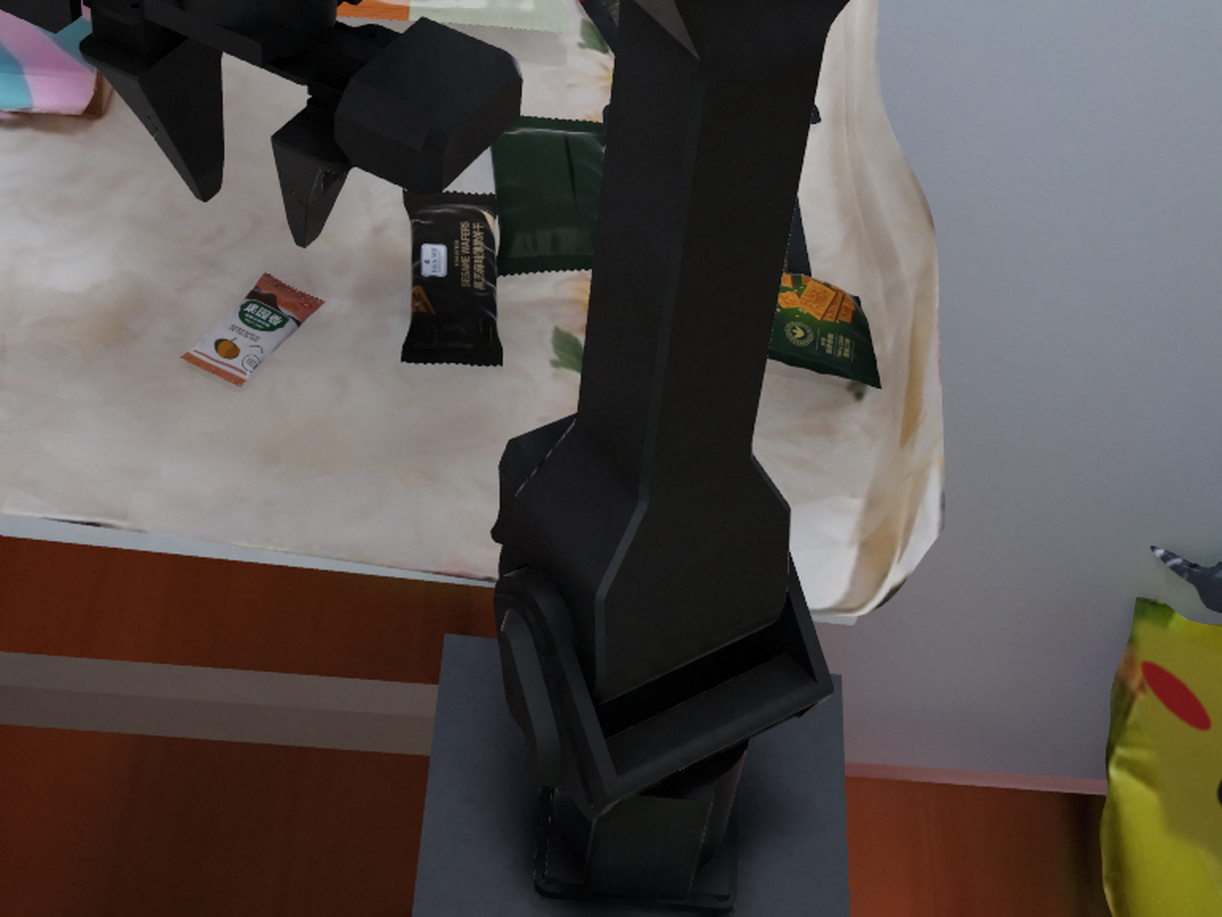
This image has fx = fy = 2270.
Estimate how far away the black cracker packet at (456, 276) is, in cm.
89.7
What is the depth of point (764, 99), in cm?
53.7
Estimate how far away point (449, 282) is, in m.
0.889
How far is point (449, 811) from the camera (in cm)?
74.2
